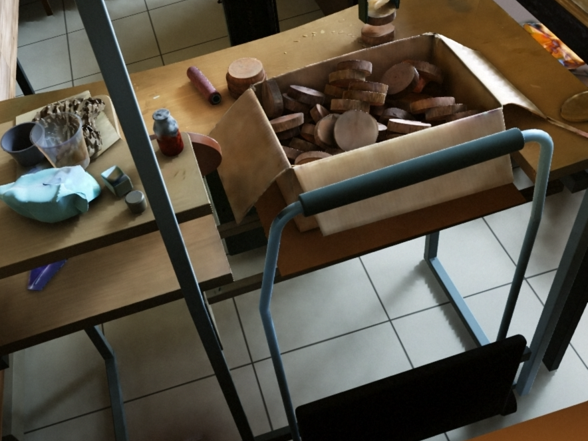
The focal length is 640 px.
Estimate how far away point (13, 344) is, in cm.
101.2
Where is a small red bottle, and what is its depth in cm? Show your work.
Position in the image: (165, 141)
Edge pixels: (159, 109), (174, 156)
Span in the image = √((174 - 159)² + (156 - 109)²) = 49 px
True span ≈ 7.4 cm
Distance = focal length × true span / span in the image = 640 × 7.4 / 49 = 96.7 cm
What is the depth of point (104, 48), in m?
0.653
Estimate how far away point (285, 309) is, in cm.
193.8
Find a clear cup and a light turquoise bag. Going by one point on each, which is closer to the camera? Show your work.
Clear cup: at (57, 130), depth ≈ 96.6 cm
Light turquoise bag: at (53, 199), depth ≈ 85.5 cm
Depths: 85.5 < 96.6
Closer to the camera: light turquoise bag
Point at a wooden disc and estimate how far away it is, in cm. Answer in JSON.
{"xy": [386, 14], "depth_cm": 130.2}
